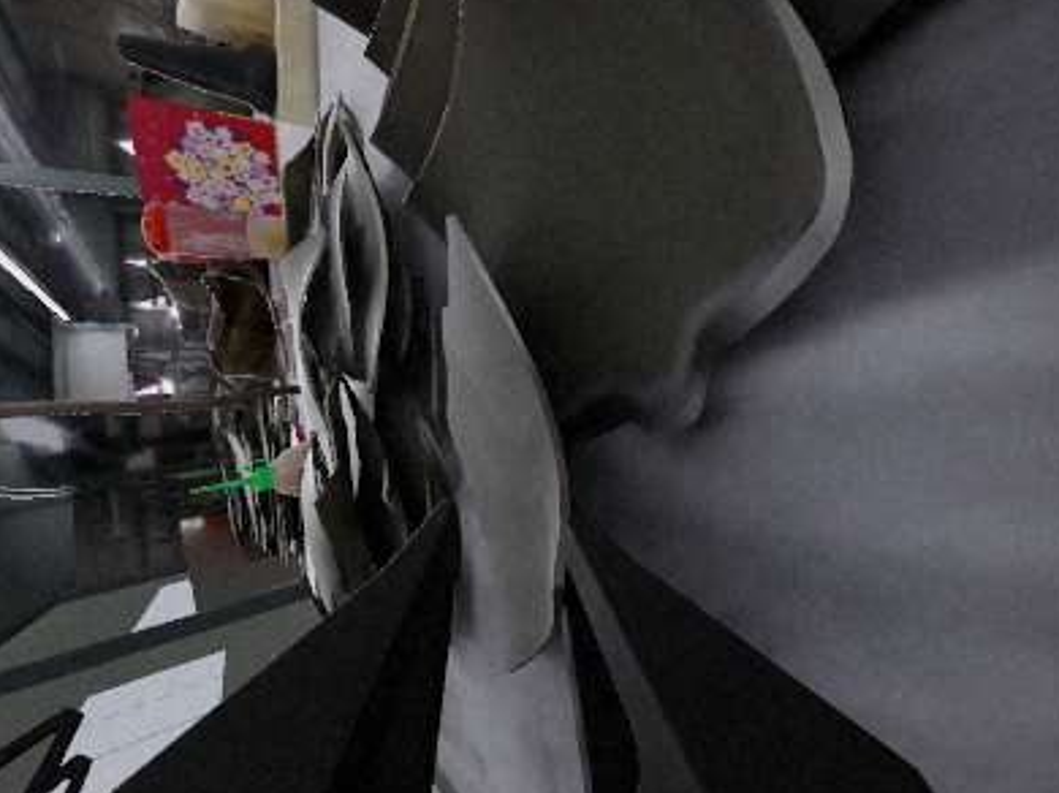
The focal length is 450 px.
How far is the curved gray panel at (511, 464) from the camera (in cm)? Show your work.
Physical size ≈ 12.5 cm
Edges: (454, 214), (552, 640)
Size in pixels = √((552 − 454)² + (640 − 214)²) = 437 px
Depth = focal length × physical size / size in pixels = 450 × 12.5 / 437 = 12.9 cm
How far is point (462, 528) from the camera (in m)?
0.251
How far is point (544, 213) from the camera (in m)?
0.140
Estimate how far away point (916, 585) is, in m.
0.082
